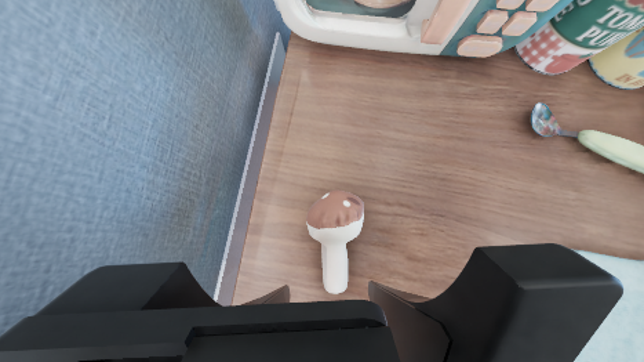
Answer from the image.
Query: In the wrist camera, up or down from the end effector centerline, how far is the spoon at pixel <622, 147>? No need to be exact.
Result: Up by 8 centimeters.
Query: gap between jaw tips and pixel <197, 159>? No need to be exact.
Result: Approximately 18 centimeters.
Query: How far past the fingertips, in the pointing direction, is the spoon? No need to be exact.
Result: Approximately 7 centimeters.
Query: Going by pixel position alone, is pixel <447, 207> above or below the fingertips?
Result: Above.
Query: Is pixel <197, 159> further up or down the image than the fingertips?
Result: Up.
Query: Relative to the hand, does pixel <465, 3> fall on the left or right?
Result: Right.
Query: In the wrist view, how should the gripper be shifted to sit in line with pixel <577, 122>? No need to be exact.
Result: Right by 25 centimeters; up by 10 centimeters.
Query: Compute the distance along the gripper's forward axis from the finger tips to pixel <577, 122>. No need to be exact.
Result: Approximately 10 centimeters.
